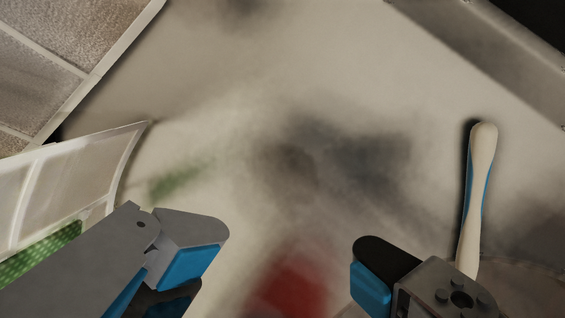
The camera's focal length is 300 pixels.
Operator: What distance is the point at <318, 291> from the camera at?
Options: 13.3 centimeters | 28.4 centimeters | 19.4 centimeters
Robot: 28.4 centimeters
Operator: is the point at <289, 279> further away than 40 centimeters from cam
Options: Yes | No
Robot: No
Operator: Give the depth of the point at <491, 300> relative to the camera.
Options: 19.2 centimeters | 8.9 centimeters | 89.3 centimeters | 41.4 centimeters
Robot: 8.9 centimeters
Operator: Work out how far the point at <467, 100> is from the camera's viewpoint.
Options: 20.7 centimeters | 59.4 centimeters | 100.4 centimeters | 35.1 centimeters
Robot: 20.7 centimeters
